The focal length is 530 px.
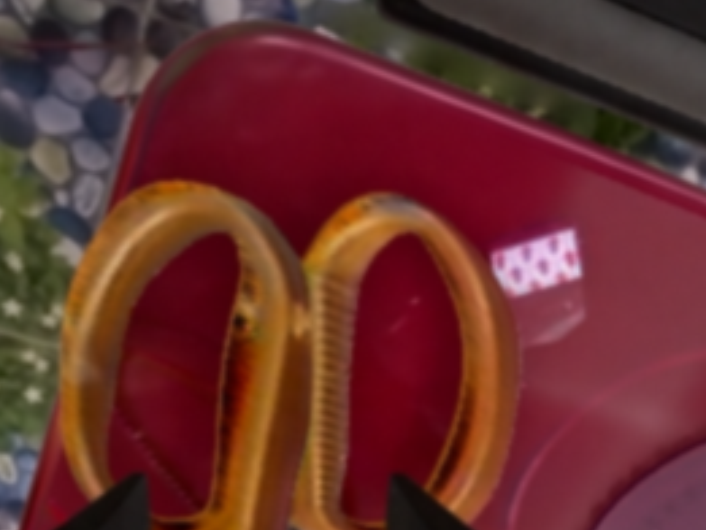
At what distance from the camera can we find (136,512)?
0.303ft

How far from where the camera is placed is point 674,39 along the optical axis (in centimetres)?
45.3

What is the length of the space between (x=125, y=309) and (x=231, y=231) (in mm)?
29

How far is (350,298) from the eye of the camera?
117 millimetres

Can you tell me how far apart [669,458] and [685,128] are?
0.515 meters

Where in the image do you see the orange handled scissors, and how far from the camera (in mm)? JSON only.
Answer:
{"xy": [298, 393], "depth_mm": 117}

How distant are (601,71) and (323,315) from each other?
45.4 centimetres

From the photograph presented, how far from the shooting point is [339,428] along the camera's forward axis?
126 mm

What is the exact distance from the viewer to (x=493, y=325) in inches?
4.85

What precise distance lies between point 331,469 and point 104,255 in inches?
2.94

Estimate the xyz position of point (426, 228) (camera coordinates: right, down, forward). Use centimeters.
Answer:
(1.3, -0.7, 11.4)

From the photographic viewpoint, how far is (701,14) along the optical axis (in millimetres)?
442

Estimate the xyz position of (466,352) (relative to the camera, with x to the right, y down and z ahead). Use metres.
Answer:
(0.024, 0.022, 0.128)

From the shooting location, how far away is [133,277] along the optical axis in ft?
0.341

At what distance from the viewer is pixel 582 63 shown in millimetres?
479
